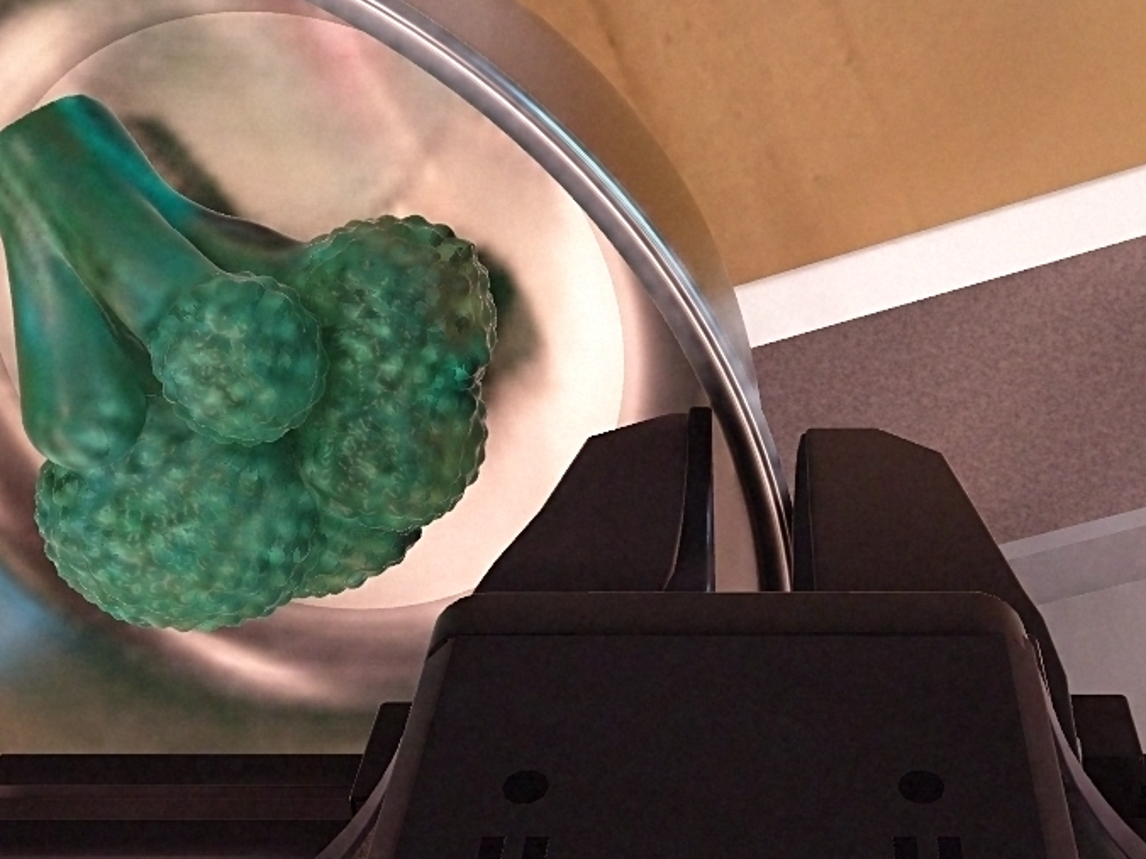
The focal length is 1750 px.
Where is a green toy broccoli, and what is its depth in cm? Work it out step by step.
Pixel: (155, 414)
Opposite edges: (18, 388), (489, 293)
Apparent size = sqrt((489 - 18)**2 + (388 - 293)**2) = 480 px
Physical size ~ 4.3 cm
Depth = focal length * physical size / apparent size = 1750 * 4.3 / 480 = 15.7 cm
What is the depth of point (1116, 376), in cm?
81.3
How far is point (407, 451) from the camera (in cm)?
16.7
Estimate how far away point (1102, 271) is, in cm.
79.1
